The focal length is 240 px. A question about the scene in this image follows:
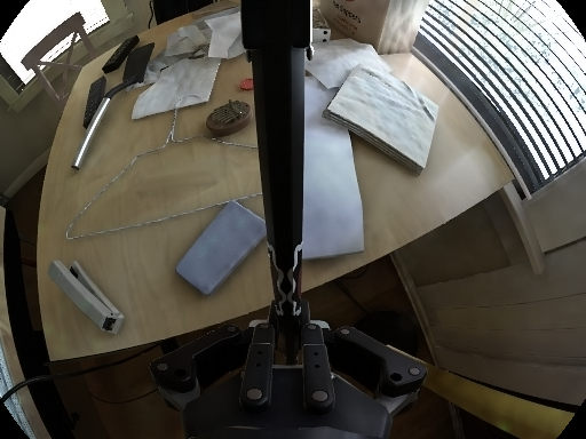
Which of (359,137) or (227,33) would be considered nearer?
(359,137)

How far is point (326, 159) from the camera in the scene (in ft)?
0.917

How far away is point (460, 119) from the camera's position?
1.122 feet

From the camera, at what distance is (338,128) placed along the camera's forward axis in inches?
12.03

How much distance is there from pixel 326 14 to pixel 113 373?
1731 mm

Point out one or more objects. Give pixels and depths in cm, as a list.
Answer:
- grey eraser (206, 270): 24.1 cm
- brown thumb piano (215, 122): 30.8 cm
- grey stapler (103, 310): 21.2 cm
- spatula (135, 60): 38.6 cm
- chair (93, 53): 68.8 cm

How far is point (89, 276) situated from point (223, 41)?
474 millimetres

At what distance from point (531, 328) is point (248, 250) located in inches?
27.10

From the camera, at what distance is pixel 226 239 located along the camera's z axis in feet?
0.831

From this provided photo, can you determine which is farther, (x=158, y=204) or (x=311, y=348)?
(x=158, y=204)

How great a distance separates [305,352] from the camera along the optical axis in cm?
10.0

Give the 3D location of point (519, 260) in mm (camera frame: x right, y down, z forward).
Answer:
(510, 92, 354)

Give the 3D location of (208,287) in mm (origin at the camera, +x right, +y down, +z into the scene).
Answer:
(-90, 73, 235)

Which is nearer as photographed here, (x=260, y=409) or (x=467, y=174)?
(x=260, y=409)

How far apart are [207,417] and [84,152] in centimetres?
48.5

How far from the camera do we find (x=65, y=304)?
0.761 ft

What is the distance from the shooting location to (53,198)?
0.970 feet

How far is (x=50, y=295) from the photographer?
0.234m
